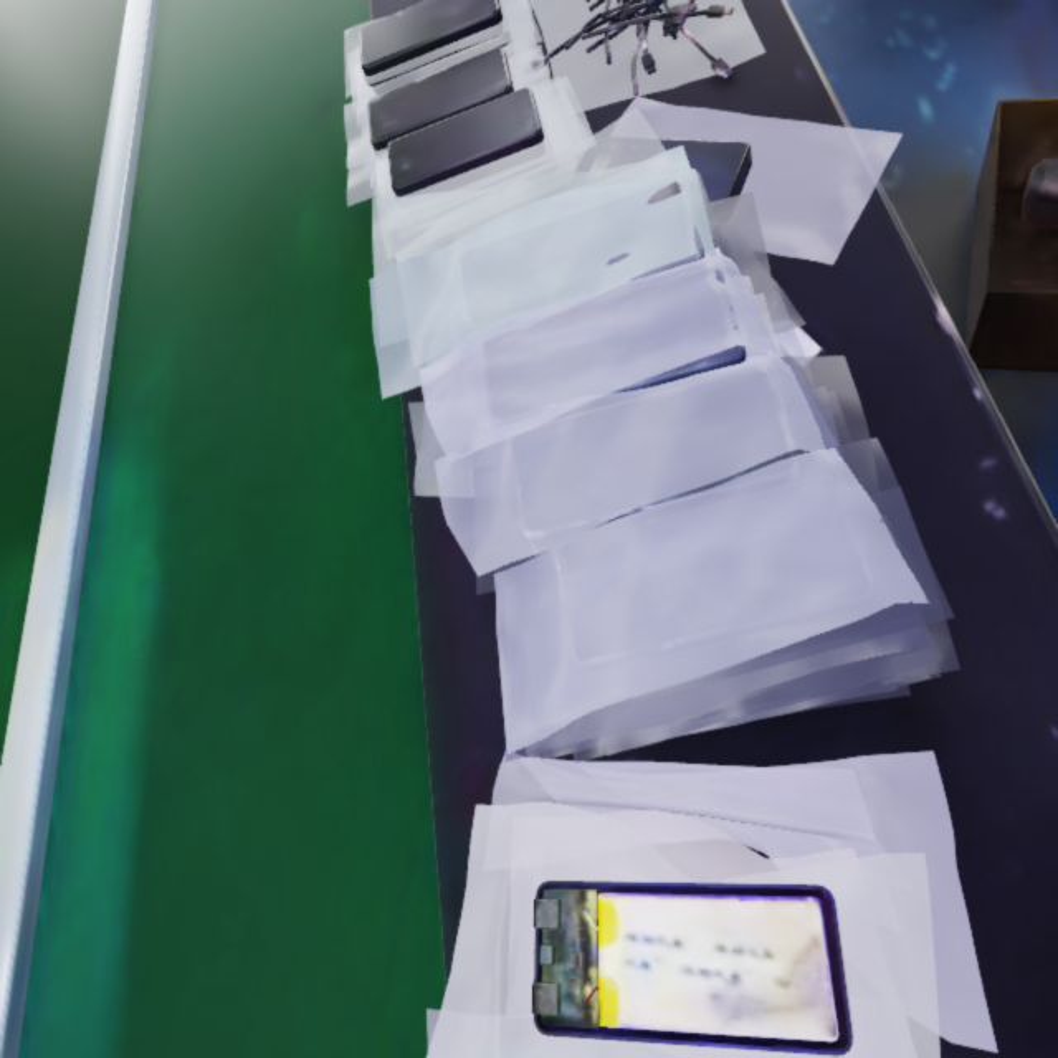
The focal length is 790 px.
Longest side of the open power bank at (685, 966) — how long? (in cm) About 14.0 centimetres, I think.
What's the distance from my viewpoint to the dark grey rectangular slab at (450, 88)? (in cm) Its depth is about 72.3 centimetres.
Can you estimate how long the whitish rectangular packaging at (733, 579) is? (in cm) I'd guess 18.1 centimetres.
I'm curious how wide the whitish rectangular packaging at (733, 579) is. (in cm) Something like 8.3 centimetres.
